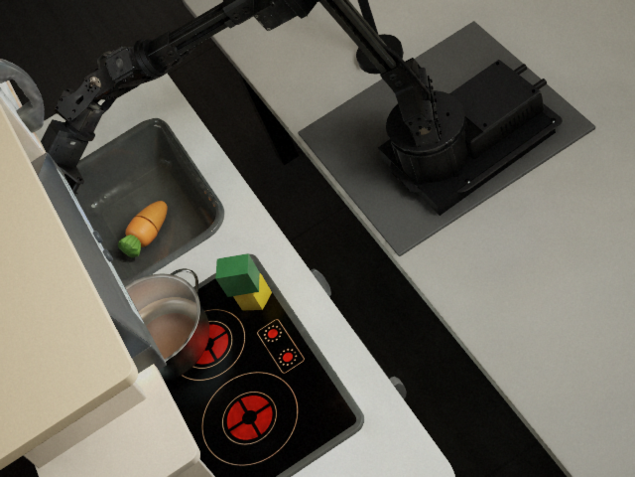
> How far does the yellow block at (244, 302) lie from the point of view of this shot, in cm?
Approximately 114.2 centimeters
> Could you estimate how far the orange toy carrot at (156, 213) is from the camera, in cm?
Approximately 133.0 centimeters
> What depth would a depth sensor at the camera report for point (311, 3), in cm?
Approximately 109.4 centimeters
